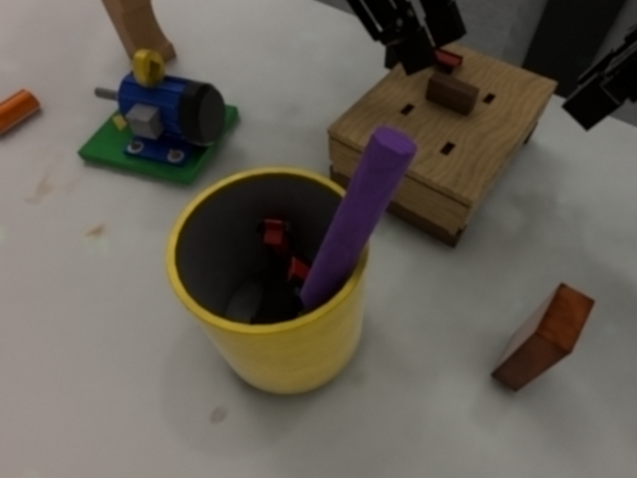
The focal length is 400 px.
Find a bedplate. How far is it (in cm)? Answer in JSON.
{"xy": [110, 142], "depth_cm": 28.2}
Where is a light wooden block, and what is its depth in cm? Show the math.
Location: (132, 9)
Opposite edges: (115, 29), (153, 11)
Apparent span = √((153 − 115)² + (29 − 11)²) = 42 px
Physical span ≈ 3.4 cm
Depth = focal length × physical span ÷ apparent span = 400 × 3.4 ÷ 42 = 32.4 cm
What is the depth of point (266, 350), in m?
0.146
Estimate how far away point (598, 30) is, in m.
0.539
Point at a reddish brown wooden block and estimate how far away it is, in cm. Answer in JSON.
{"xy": [545, 334], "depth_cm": 15.7}
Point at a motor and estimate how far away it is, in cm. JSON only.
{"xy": [167, 113], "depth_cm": 25.4}
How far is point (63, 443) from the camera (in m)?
0.187
